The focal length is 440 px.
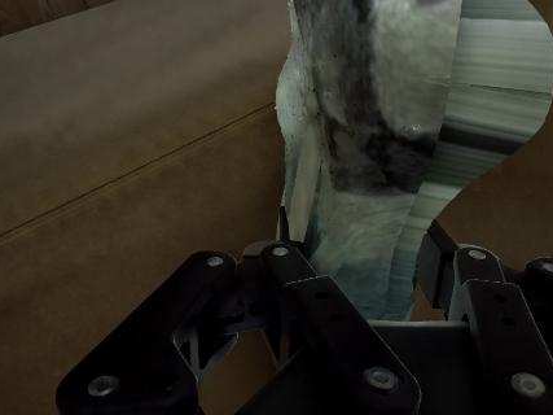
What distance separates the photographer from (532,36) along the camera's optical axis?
0.11 metres

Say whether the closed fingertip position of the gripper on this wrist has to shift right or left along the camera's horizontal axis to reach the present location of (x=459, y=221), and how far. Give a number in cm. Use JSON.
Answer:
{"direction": "right", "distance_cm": 8.8}

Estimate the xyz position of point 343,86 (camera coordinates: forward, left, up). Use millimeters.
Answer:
(96, -15, 27)

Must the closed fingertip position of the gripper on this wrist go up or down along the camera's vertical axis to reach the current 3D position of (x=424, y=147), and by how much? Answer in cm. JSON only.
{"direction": "up", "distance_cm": 2.1}

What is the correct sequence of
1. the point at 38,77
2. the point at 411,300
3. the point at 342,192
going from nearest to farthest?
the point at 342,192 → the point at 411,300 → the point at 38,77

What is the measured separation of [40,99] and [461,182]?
0.25 meters

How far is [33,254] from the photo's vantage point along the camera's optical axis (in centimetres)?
15.0

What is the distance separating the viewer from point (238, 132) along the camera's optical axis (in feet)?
0.59

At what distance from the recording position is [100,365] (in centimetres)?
8.1

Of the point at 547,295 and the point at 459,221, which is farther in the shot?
the point at 459,221

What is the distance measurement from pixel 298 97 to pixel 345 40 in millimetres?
50

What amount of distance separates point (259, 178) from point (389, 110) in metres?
0.10

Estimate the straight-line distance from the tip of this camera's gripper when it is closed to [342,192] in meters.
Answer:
0.06

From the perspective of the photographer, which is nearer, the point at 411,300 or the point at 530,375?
the point at 530,375

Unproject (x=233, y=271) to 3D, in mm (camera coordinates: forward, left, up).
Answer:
(117, 11, -17)

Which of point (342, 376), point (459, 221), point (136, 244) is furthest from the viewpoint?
point (459, 221)

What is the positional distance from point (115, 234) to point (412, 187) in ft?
0.35

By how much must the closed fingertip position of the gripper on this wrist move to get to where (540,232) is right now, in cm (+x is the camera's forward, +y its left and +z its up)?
(7.8, -12.5, -0.7)

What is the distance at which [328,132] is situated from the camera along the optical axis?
110mm

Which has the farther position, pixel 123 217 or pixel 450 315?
pixel 123 217

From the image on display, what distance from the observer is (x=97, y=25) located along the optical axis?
48.6 cm

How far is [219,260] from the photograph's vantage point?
119 mm

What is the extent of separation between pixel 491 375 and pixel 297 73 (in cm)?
9.6

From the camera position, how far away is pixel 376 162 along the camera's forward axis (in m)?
0.10

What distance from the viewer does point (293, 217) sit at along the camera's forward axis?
0.454ft

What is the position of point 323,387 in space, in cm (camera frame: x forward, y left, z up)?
(8.1, -0.9, -3.3)

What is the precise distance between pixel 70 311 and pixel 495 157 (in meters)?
0.15
